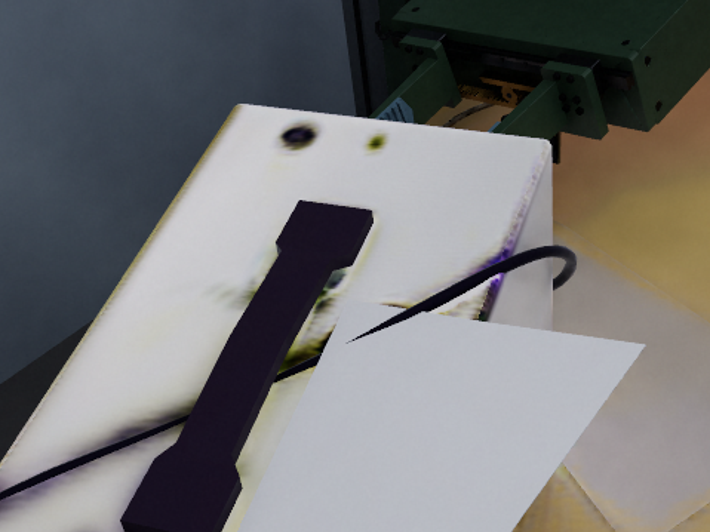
In camera coordinates, the white paper sheet near (409,457) has a depth of 0.414 meters.
The scene depth at the spot at (649,354) is 0.657 meters.
Of the pair the spot at (160,452) and the spot at (675,80), the one farther out is the spot at (675,80).
Comparing the spot at (294,320) with the spot at (478,67), the object at greater depth is the spot at (478,67).
In this photo, of the spot at (642,346) and the spot at (595,483), the one closer to the camera is the spot at (642,346).
The spot at (649,354) and the spot at (675,80) are 0.132 meters apart.
